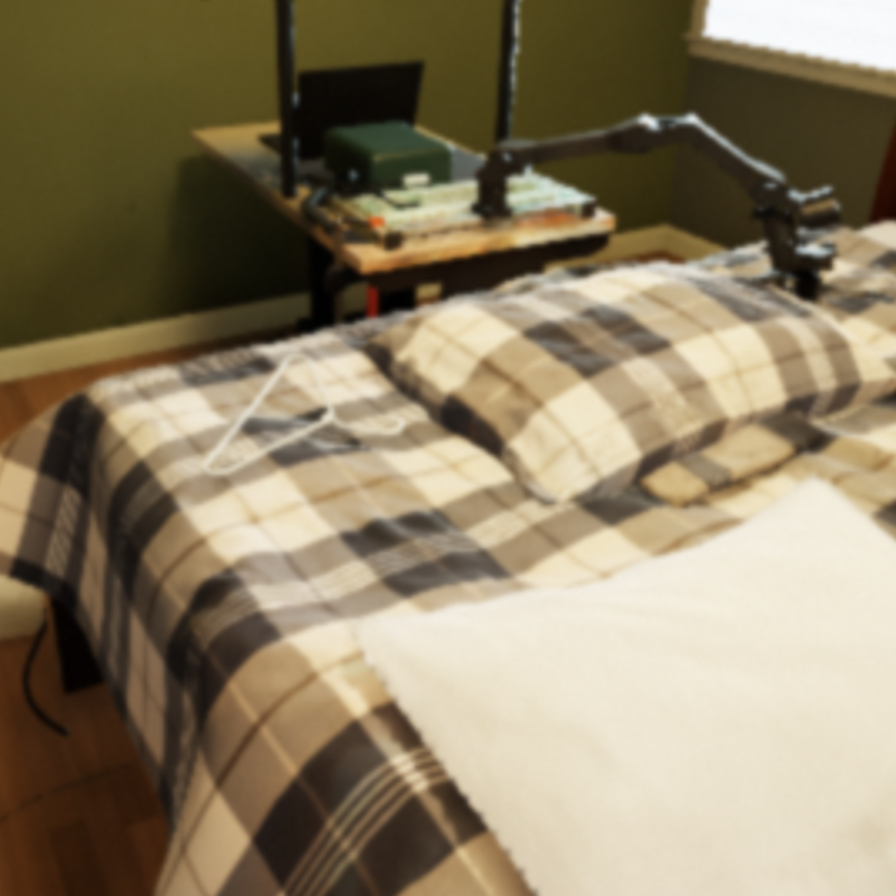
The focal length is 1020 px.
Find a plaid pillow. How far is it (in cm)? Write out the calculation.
Pixel: (573, 356)
Edges: (451, 433), (860, 341)
Size in the image = √((860 - 451)² + (433 - 341)²) = 419 px
Real size ≈ 65.9 cm
Distance = focal length · real size / size in the image = 1020 · 65.9 / 419 = 160.4 cm
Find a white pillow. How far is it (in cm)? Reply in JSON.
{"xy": [623, 743], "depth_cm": 83.9}
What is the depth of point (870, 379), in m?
1.572
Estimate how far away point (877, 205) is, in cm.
270.3
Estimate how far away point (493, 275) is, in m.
2.106
